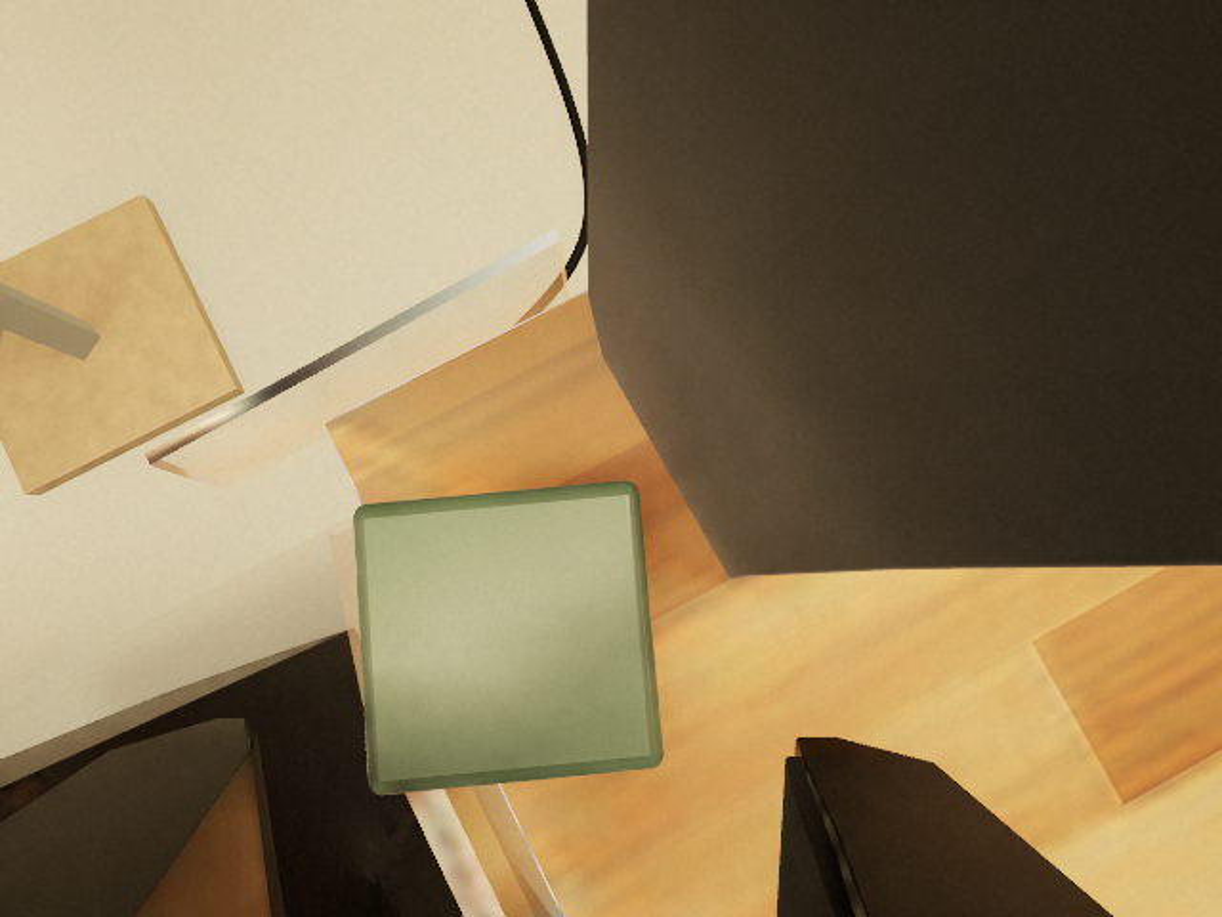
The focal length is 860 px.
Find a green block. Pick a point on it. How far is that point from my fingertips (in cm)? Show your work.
Where the fingertips would meet: at (529, 841), depth: about 7.2 cm
Green block: at (459, 698), depth: about 8.5 cm
Ahead = object depth - fingertip depth = 8.5 - 7.2 = 1.3 cm
Right of the fingertips: about -0.8 cm
Down from the fingertips: about -0.8 cm
Distance = sqrt(ahead^2 + right^2 + down^2) = sqrt(1.3^2 + (-0.8)^2 + (-0.8)^2) = 1.7 cm
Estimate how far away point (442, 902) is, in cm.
49.1
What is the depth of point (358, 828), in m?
0.457
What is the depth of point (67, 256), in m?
0.682
